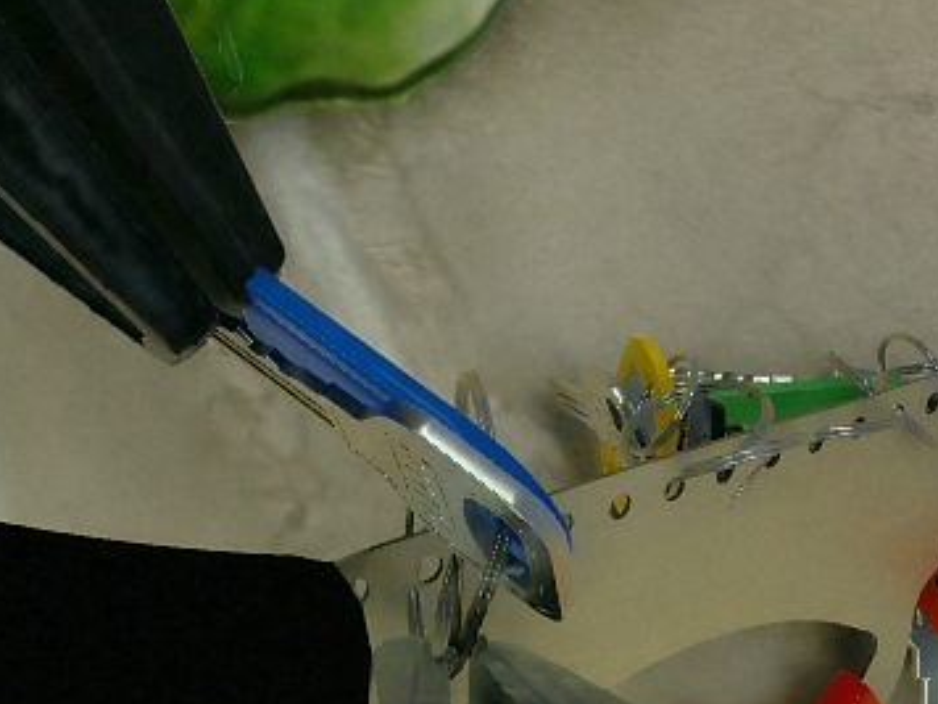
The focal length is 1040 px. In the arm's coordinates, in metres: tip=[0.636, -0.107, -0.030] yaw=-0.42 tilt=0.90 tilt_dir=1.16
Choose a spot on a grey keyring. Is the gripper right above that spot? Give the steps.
Grey keyring: pixel (833, 541)
Where the gripper would land: (446, 629)
Error right in the picture ≈ 0.062 m
Error up in the picture ≈ 0.015 m
Picture right, in the arm's axes = (cos(yaw), sin(yaw)) = (cos(-0.42), sin(-0.42)) = (0.913, -0.408)
Picture up, in the arm's axes = (-sin(yaw), cos(yaw)) = (0.408, 0.913)
Move = error right · picture right + error up · picture up = 0.062 · (0.913, -0.408) + 0.015 · (0.408, 0.913) = (0.063, -0.012) m
New position = tip + move = (0.636, -0.107) + (0.063, -0.012) = (0.699, -0.119) m
Distance to move = √(0.063² + (-0.012)²) = 0.064 m
Lined up (within 0.02 m)? 0.064 ≥ 0.02, so no
